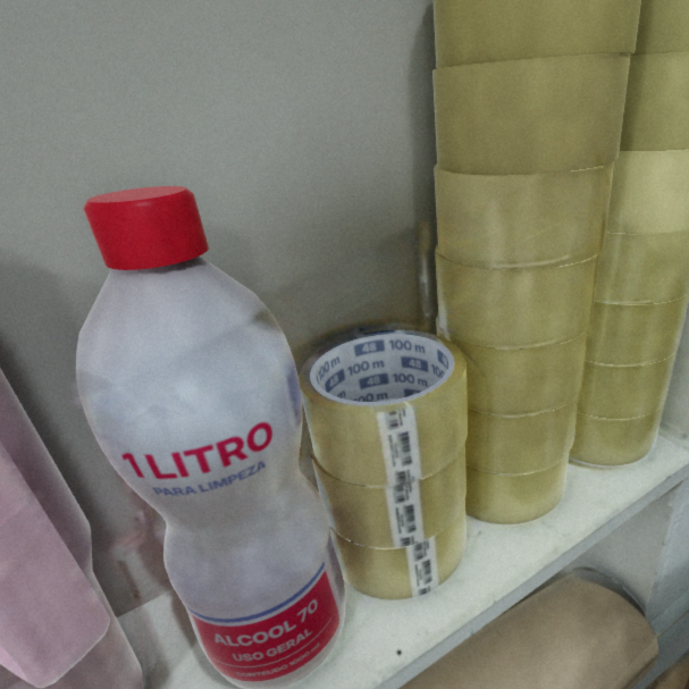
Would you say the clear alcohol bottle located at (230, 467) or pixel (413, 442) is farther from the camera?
Measured from the camera, the farther of the clear alcohol bottle located at (230, 467) and pixel (413, 442) is pixel (413, 442).
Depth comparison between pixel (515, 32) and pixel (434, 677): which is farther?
Between pixel (515, 32) and pixel (434, 677), the object deeper in the scene is pixel (434, 677).
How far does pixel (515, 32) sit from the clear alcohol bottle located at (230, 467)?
The real-world distance between the clear alcohol bottle located at (230, 467) and pixel (515, 32) is approximately 0.210 metres.
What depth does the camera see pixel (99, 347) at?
Pixel (99, 347) appears at a camera distance of 0.178 metres.
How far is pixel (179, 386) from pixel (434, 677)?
The real-world distance between pixel (179, 386) and pixel (434, 677) is approximately 0.375 metres.
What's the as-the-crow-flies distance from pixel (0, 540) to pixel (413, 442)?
Straight-line distance, pixel (0, 540) to pixel (413, 442): 0.155 metres.
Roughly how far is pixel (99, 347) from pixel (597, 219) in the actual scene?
Taking depth into account, pixel (99, 347) and pixel (597, 219) are 0.229 metres apart.
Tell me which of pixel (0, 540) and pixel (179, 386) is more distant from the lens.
Of the two, pixel (0, 540) and pixel (179, 386), the farther is pixel (179, 386).
